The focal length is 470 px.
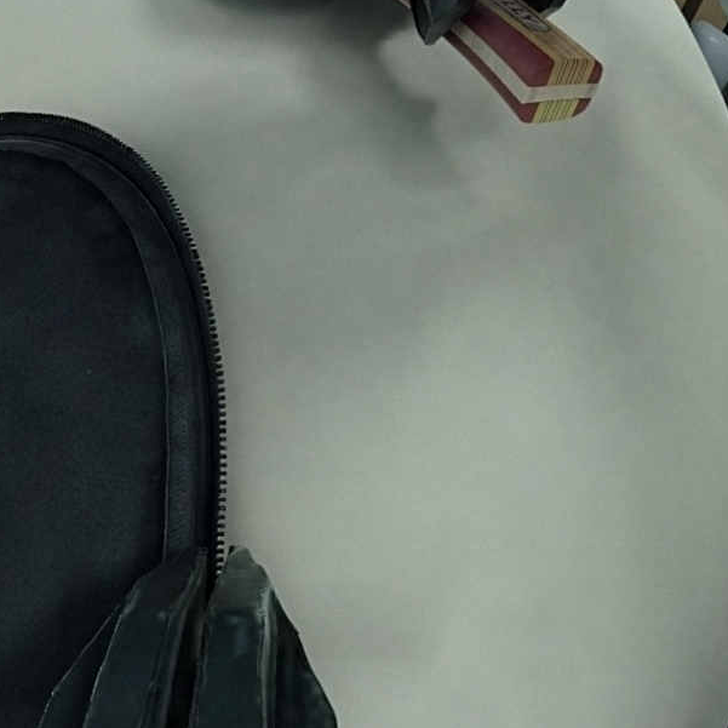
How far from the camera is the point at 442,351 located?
0.119 m

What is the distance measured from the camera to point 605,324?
0.431 feet

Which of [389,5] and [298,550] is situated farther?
[389,5]

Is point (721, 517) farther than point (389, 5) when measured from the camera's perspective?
No

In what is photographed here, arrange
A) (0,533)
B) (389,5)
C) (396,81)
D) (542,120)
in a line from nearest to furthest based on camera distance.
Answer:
(0,533)
(542,120)
(396,81)
(389,5)

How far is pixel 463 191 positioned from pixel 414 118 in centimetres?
3.6

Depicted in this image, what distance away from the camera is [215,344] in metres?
0.091

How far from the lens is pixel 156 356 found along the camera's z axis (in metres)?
0.099

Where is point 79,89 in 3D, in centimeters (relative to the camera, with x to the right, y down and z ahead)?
(-10.8, -10.7, 13.6)

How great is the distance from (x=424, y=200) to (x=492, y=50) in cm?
5.0

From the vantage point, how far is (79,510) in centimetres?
8.4

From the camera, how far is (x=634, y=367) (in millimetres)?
128

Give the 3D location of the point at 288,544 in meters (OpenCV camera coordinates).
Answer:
(-0.015, 0.040, 0.097)

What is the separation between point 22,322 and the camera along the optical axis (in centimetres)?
9.4

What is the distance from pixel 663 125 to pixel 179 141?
8.90 inches

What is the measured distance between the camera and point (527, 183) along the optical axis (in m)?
0.147

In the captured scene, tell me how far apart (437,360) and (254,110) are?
10.4 centimetres

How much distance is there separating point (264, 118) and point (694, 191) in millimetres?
188

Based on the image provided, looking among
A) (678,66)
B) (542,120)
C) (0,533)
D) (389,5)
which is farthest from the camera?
(678,66)

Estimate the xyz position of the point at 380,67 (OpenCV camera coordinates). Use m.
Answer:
(0.011, -0.116, 0.161)

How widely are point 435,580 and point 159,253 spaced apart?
0.329 ft

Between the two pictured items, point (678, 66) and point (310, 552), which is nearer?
point (310, 552)

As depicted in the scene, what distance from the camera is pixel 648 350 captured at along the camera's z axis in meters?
0.131
